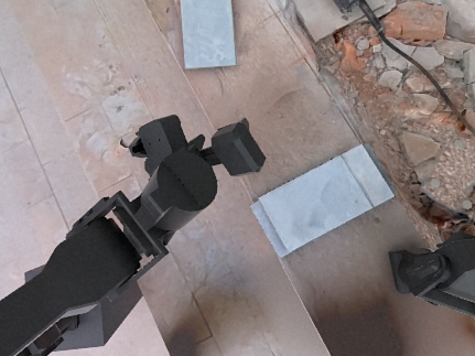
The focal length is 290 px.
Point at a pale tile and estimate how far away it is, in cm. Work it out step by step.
Position in the image: (357, 174)
Edge pixels: (273, 225), (377, 169)
Span in the image = sqrt((377 - 273)^2 + (225 - 169)^2) = 118 px
True span ≈ 19.8 cm
Depth = focal length * true span / span in the image = 290 * 19.8 / 118 = 48.7 cm
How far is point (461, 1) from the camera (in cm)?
57.1
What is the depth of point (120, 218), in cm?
27.6
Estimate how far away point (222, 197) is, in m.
0.686
